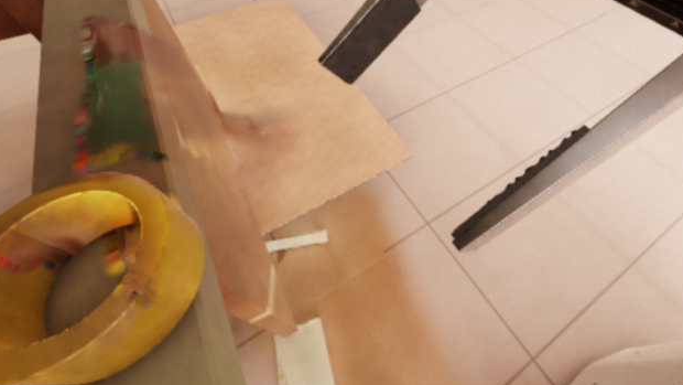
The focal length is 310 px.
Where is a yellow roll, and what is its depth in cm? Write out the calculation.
Pixel: (138, 321)
Endpoints: (82, 175), (82, 383)
Size in pixels = 383 - 175 = 208 px
True size ~ 10.9 cm
Distance from the camera = focal length * true size / size in pixels = 310 * 10.9 / 208 = 16.2 cm
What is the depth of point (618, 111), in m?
0.086
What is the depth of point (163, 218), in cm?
17.2
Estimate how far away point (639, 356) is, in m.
0.418
